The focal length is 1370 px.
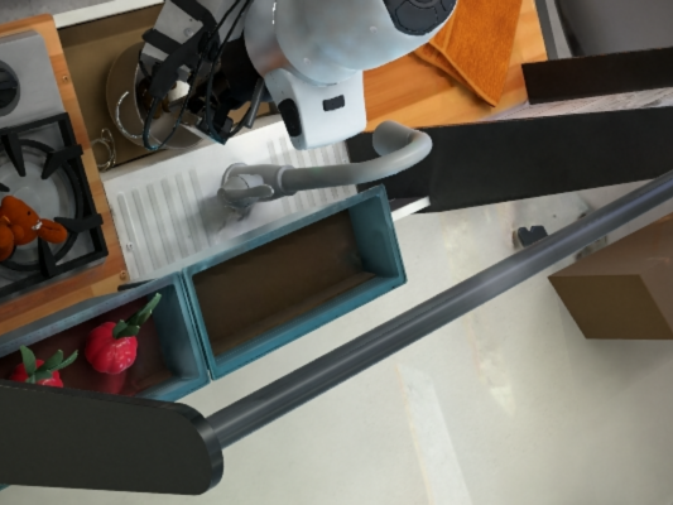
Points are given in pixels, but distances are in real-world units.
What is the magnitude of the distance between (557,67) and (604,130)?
0.444m

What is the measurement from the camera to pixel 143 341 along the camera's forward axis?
1152mm

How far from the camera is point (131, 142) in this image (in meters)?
1.437

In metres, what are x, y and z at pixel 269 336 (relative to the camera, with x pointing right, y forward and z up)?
(-0.060, 1.226, -0.075)

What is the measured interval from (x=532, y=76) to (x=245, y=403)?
1.084 m

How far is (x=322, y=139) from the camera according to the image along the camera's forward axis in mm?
1071

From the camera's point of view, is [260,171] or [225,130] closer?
[225,130]

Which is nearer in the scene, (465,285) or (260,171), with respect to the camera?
(465,285)

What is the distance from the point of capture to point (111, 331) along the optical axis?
109.1 cm

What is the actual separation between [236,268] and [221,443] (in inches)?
20.41

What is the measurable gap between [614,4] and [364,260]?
848 mm

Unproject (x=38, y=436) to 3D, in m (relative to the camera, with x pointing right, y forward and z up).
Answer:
(-0.177, 0.814, -0.109)

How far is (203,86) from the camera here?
1162 mm

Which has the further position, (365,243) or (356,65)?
(365,243)

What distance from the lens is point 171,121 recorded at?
1464 millimetres

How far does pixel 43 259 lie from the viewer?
120.1cm

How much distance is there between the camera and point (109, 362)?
42.83 inches

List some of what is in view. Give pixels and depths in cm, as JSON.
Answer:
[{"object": "toy radish", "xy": [119, 340], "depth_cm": 108.9}, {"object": "empty teal planter box", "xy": [376, 212], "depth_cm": 132.0}, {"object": "gray faucet spout", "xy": [405, 142], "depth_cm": 132.7}, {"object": "gray faucet lever", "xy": [236, 186], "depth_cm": 132.9}]
